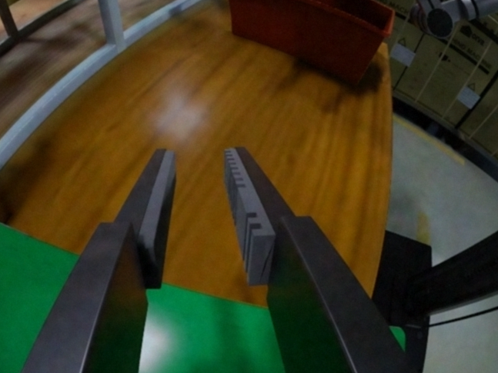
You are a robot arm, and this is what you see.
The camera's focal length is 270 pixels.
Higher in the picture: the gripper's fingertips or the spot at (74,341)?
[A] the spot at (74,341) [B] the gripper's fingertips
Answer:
B
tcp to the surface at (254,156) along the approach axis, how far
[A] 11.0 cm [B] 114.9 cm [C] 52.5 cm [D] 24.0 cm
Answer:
D
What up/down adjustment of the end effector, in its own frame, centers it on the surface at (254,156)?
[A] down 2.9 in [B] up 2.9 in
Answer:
A
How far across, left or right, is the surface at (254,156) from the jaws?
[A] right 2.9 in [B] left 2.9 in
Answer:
A
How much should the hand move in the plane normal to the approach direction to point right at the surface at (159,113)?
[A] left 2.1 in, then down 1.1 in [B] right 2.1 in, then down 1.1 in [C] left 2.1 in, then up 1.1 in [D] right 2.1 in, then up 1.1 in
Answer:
A
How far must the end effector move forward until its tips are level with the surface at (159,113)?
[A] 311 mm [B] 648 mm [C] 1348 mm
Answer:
A
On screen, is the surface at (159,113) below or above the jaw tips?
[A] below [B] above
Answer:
B
